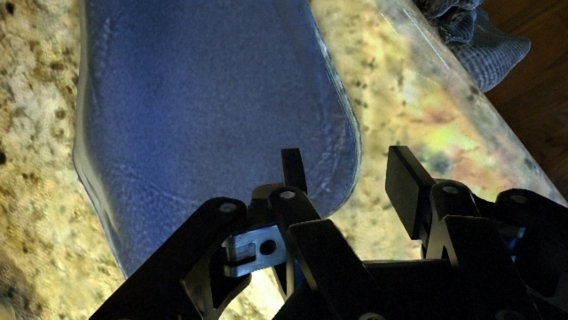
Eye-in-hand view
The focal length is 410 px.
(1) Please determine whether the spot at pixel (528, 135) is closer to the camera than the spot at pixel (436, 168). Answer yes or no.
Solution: no
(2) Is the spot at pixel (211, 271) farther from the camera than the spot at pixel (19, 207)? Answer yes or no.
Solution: no
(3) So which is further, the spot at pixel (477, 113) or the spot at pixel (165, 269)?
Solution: the spot at pixel (477, 113)
